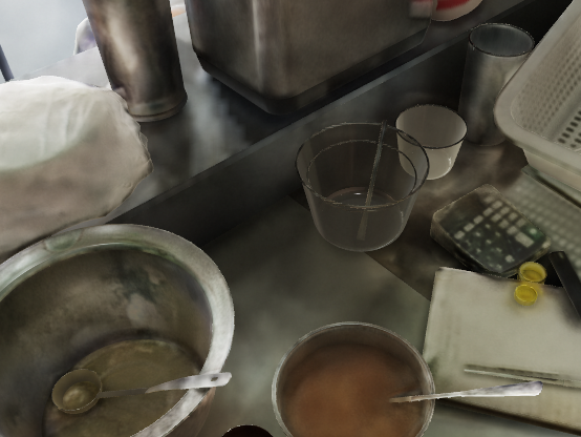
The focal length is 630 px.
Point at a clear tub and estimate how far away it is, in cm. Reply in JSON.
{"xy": [342, 173], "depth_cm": 91.7}
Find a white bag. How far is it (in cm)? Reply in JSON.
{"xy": [16, 136], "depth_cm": 62.3}
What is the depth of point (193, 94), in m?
0.877
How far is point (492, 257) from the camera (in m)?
0.826
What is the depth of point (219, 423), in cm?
68.7
